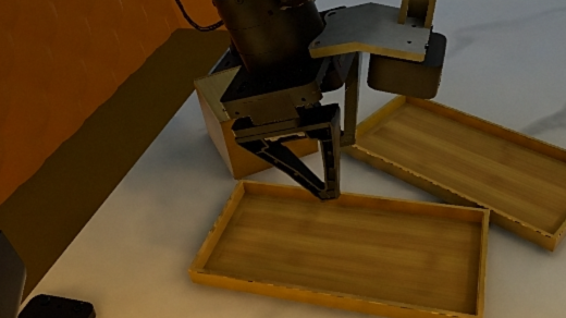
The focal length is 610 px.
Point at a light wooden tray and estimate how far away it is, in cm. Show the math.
Position in the image: (335, 263)
Endpoints: (213, 226), (486, 272)
Span in the image = √((486 - 213)² + (272 - 226)²) = 277 px
Actual span ≈ 28.1 cm
Distance from the camera = focal length × actual span / span in the image = 610 × 28.1 / 277 = 61.9 cm
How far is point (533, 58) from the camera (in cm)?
91.6
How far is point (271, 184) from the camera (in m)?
0.691
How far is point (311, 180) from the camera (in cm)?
40.9
